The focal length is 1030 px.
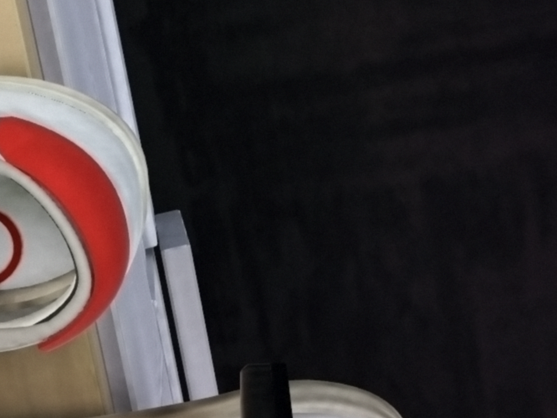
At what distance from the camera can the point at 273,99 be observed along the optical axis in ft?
3.848

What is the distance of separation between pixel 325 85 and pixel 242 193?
15.5 centimetres

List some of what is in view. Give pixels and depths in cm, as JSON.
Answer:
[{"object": "long grey slab", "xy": [206, 386], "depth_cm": 98.3}]

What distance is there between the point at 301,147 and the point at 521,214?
11.03 inches

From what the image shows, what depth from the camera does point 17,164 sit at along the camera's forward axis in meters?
0.228

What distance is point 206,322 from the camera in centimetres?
121.9

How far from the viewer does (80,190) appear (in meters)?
0.230

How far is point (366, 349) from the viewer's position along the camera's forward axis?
125.6 centimetres

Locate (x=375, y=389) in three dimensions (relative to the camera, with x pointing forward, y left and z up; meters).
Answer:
(1.269, -0.118, -0.221)

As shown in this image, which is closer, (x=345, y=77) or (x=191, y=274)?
(x=191, y=274)

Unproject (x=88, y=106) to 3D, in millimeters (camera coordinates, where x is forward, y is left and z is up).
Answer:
(275, 51, 27)

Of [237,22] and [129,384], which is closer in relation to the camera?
[129,384]

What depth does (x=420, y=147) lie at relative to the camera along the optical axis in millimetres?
1210

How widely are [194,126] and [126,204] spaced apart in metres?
0.920

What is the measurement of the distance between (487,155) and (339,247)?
203 millimetres

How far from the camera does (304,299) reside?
4.036ft

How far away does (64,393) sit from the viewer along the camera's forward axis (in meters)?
0.313

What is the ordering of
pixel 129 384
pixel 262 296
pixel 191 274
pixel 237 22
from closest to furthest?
pixel 129 384 → pixel 191 274 → pixel 237 22 → pixel 262 296
